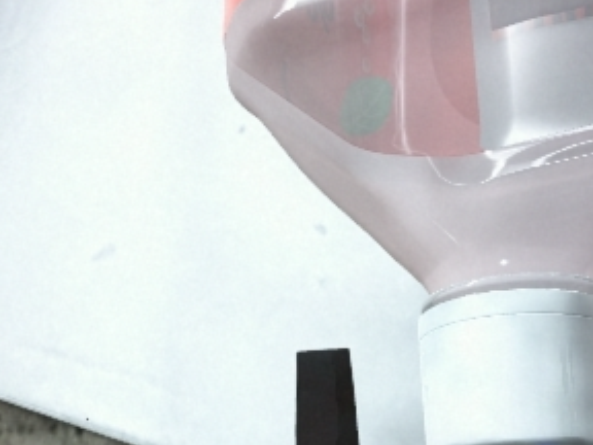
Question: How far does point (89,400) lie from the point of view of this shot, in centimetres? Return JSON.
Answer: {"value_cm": 30.0}

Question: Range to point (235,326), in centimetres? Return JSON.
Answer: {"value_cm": 28.1}

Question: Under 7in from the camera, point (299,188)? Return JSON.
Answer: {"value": false}

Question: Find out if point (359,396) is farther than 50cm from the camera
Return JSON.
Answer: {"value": false}

